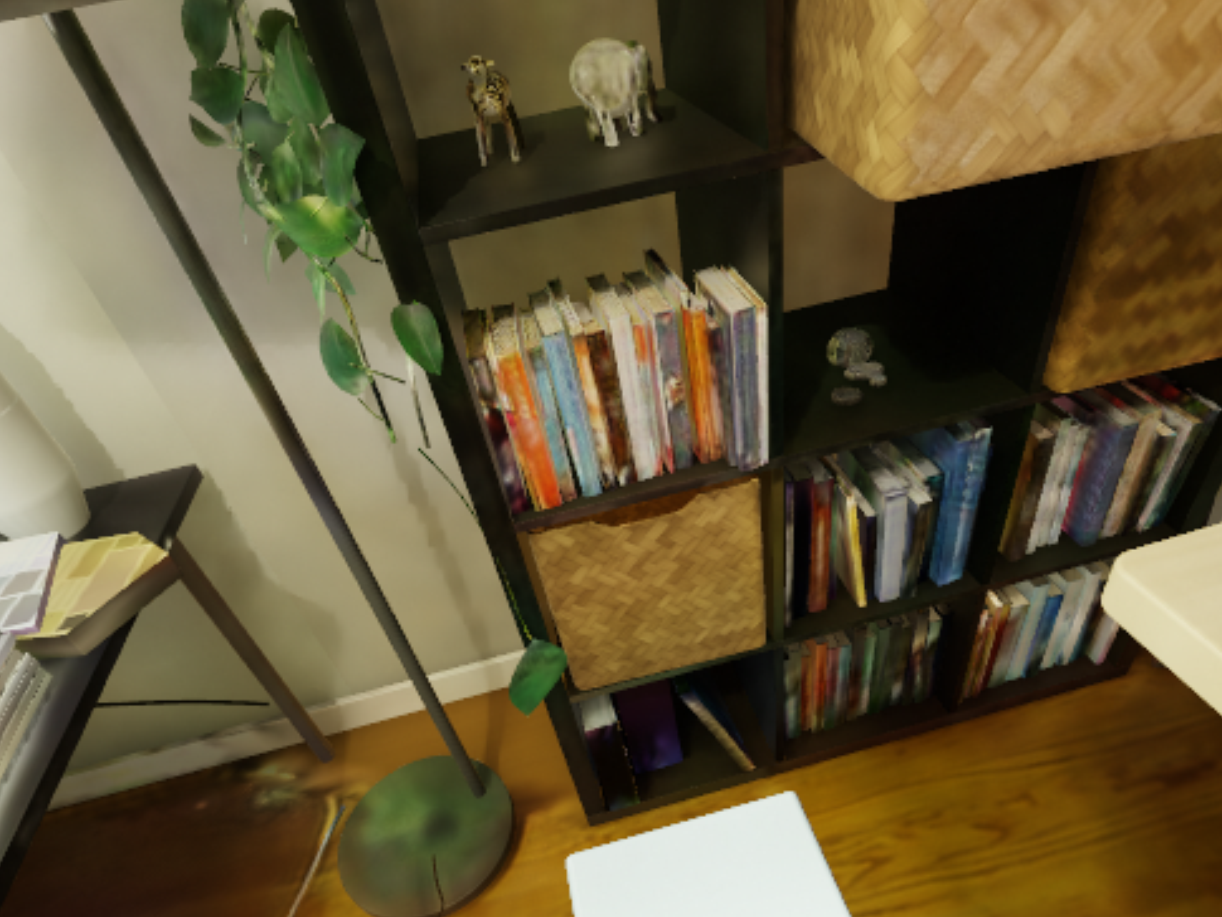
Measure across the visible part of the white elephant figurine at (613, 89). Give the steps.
Real size ≈ 7.8 cm
Edges: (582, 100), (652, 77)
Size in pixels = √((652 - 582)² + (100 - 77)²) = 74 px
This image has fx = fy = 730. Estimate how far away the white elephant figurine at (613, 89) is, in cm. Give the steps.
Depth = focal length × real size / size in pixels = 730 × 7.8 / 74 = 76.9 cm
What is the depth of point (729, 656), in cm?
115.7
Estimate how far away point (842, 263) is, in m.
1.214
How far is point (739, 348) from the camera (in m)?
0.803
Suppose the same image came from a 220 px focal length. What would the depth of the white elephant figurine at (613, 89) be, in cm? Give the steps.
Depth = focal length × real size / size in pixels = 220 × 7.8 / 74 = 23.2 cm
